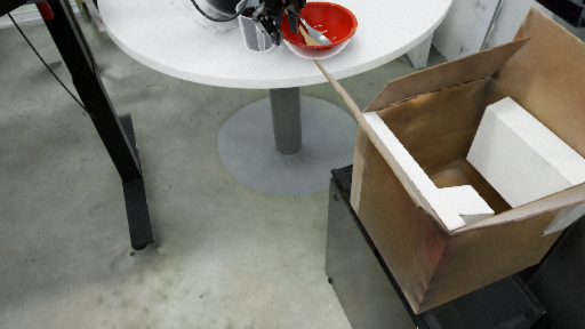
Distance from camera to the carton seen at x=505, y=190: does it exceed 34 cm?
Yes.
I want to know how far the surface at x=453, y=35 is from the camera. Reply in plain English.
Roughly 194 cm.
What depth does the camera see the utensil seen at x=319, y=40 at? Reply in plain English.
Somewhere near 94 cm.
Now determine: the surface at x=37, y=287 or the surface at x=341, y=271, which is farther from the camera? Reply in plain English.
Farther: the surface at x=37, y=287
